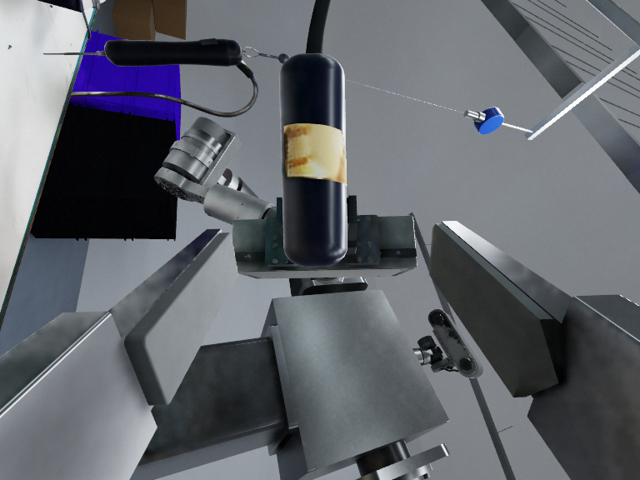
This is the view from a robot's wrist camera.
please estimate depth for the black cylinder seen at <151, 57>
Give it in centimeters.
Around 44.3 centimeters.
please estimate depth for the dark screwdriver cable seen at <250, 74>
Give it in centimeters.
Around 51.8 centimeters.
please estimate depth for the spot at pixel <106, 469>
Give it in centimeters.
Around 3.7 centimeters.
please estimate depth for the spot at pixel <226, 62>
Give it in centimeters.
Around 48.9 centimeters.
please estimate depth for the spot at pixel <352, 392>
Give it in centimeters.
Around 45.7 centimeters.
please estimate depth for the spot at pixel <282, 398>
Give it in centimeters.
Around 42.4 centimeters.
